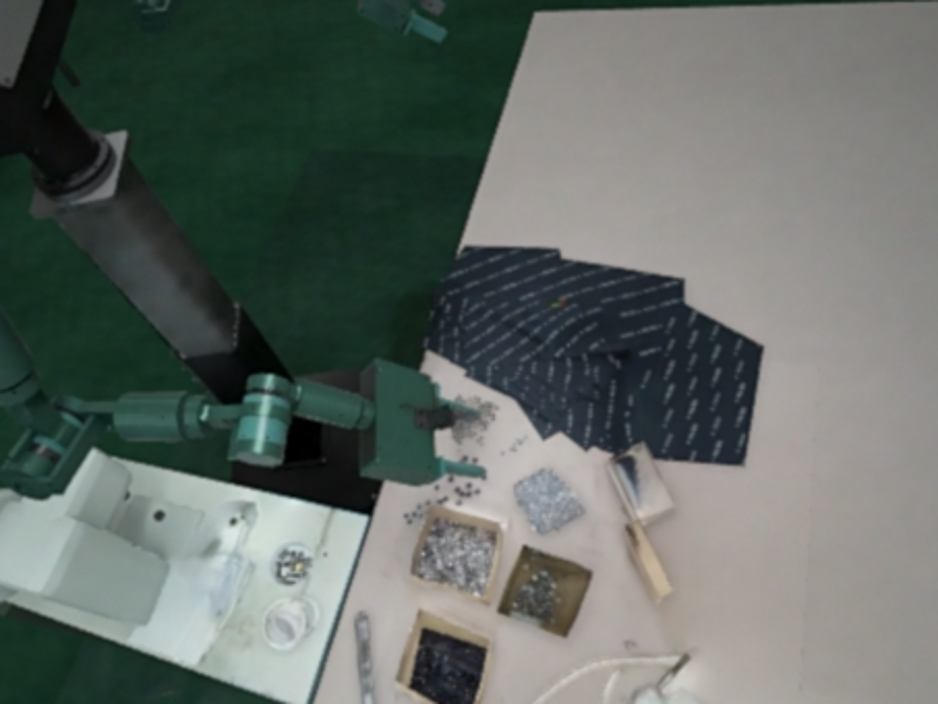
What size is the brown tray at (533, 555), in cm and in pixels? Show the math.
True size ≈ 14.4 cm
Edges: (509, 577), (581, 604)
Size in the image = √((581 − 509)² + (604 − 577)²) = 77 px
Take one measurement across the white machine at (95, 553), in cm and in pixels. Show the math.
True size ≈ 27.9 cm
Edges: (80, 610), (120, 464)
Size in the image = √((120 − 80)² + (610 − 464)²) = 151 px
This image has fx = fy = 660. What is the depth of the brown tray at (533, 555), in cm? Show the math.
Distance = focal length × true size / size in the image = 660 × 14.4 / 77 = 123.4 cm
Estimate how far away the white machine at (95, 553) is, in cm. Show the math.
Distance = focal length × true size / size in the image = 660 × 27.9 / 151 = 121.9 cm
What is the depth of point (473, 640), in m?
1.244
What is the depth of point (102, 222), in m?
1.078
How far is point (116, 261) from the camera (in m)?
1.162
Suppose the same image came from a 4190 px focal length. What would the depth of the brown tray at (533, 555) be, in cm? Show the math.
Distance = focal length × true size / size in the image = 4190 × 14.4 / 77 = 783.6 cm
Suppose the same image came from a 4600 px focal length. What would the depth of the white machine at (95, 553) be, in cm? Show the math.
Distance = focal length × true size / size in the image = 4600 × 27.9 / 151 = 849.9 cm
